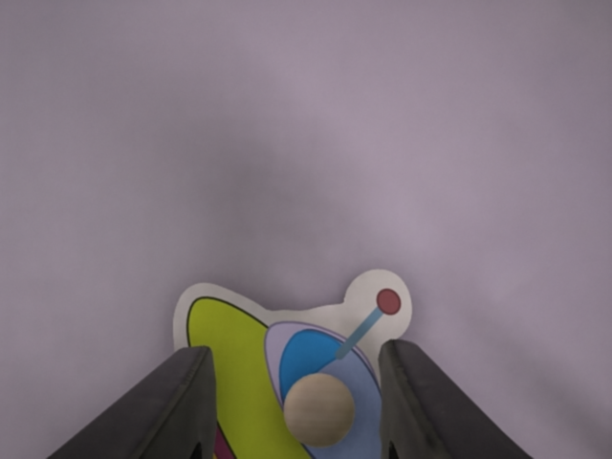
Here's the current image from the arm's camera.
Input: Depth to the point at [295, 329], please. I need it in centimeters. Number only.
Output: 11.1
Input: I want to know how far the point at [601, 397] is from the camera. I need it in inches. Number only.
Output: 4.4
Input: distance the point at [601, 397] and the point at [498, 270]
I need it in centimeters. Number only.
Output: 3.2
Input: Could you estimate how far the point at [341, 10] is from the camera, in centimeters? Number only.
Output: 13.3
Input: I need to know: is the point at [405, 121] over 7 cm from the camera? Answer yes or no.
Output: yes
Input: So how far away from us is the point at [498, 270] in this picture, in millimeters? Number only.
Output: 118
